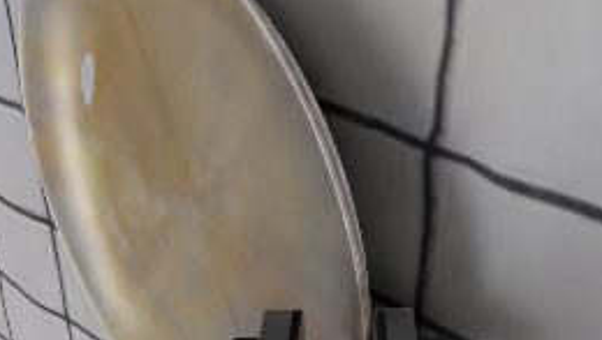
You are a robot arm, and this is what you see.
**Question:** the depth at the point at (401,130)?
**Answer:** 15.5 centimetres

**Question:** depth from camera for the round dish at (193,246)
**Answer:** 20.9 centimetres

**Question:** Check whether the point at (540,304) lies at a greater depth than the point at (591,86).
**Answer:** yep

